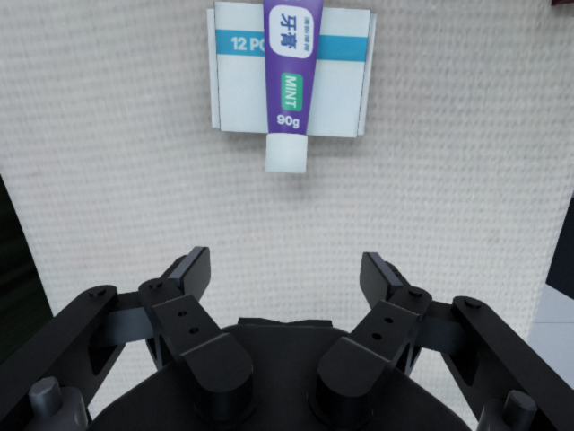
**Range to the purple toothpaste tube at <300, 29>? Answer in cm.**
Depth: 19.5 cm.

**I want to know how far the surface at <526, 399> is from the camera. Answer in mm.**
60 mm from the camera.

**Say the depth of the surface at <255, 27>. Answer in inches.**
Somewhere near 8.2 in.

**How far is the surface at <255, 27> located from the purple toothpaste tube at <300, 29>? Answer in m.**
It's about 0.040 m.

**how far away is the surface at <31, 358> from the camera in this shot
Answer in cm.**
6.7 cm from the camera.

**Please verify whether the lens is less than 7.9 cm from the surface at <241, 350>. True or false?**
true

